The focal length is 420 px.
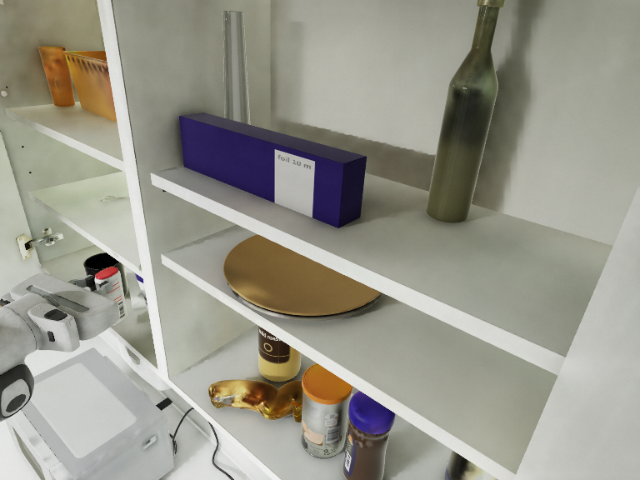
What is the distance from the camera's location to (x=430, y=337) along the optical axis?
529mm

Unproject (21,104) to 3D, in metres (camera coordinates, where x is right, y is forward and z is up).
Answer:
(-0.684, 0.966, 0.310)

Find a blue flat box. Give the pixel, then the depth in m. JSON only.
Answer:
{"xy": [222, 142], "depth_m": 0.564}

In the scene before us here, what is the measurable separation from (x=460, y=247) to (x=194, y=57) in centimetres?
45.5

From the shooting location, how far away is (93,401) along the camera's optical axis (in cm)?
124.5

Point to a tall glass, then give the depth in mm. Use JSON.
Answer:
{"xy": [239, 108], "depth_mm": 627}

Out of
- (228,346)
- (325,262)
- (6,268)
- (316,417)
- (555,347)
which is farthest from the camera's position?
(6,268)

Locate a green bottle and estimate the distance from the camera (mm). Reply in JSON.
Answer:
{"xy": [478, 84], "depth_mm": 438}

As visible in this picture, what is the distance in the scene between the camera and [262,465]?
64.7 cm

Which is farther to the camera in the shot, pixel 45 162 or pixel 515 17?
pixel 45 162

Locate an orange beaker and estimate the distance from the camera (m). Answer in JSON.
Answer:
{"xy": [54, 77], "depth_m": 0.953}

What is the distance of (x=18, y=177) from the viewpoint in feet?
3.315

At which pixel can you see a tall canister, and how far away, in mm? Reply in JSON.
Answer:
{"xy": [332, 424], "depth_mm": 622}

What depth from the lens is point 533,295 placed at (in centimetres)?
38.0

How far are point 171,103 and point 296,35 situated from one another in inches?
8.89

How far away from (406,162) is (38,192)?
914 millimetres

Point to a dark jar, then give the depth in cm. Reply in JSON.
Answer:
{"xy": [365, 461], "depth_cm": 59.0}

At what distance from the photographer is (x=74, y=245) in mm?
1168

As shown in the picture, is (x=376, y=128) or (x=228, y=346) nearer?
(x=376, y=128)

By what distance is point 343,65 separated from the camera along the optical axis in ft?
2.063

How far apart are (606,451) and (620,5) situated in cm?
45.6

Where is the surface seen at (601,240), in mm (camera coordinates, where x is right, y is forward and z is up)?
(324, 486, 0)

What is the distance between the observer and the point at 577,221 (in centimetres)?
49.6
